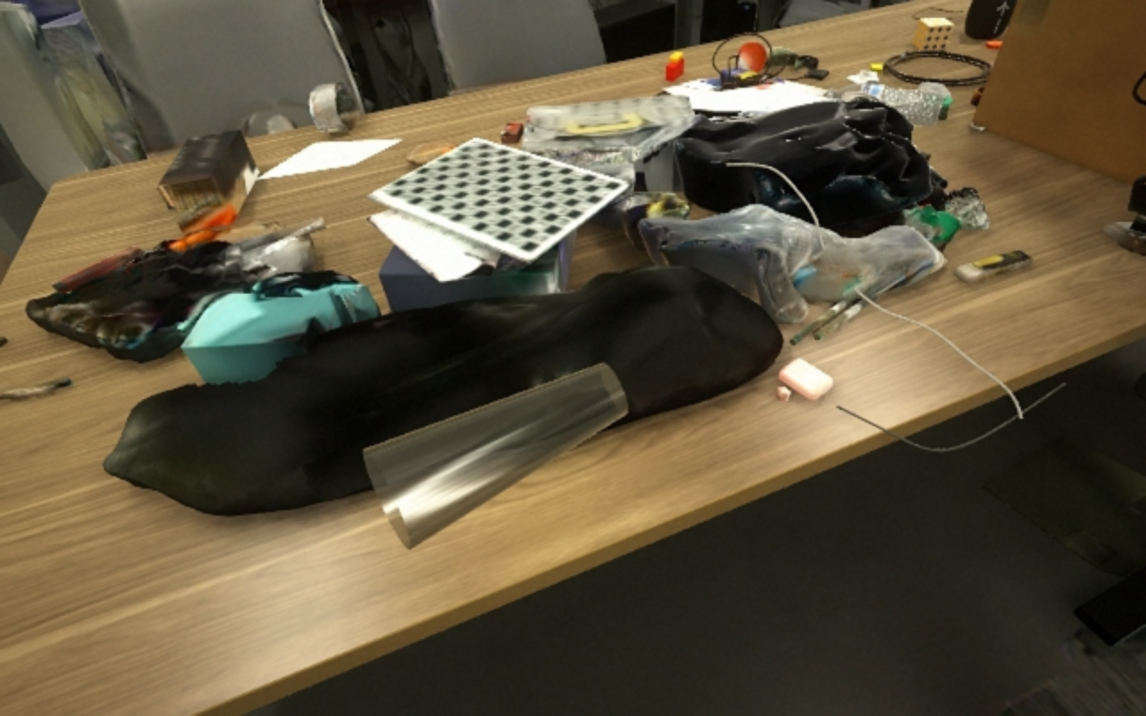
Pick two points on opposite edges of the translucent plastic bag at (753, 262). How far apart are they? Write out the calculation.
True span ≈ 35.2 cm
Endpoints: (648, 252), (921, 278)
Span in pixels = √((921 − 648)² + (278 − 252)²) = 274 px
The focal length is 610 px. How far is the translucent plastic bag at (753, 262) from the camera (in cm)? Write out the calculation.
Distance = focal length × true span ÷ span in pixels = 610 × 35.2 ÷ 274 = 78.4 cm
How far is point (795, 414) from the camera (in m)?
0.65
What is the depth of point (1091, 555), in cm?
126.8
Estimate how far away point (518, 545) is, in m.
0.56
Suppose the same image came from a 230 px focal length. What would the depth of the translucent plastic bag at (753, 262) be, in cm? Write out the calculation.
Distance = focal length × true span ÷ span in pixels = 230 × 35.2 ÷ 274 = 29.5 cm
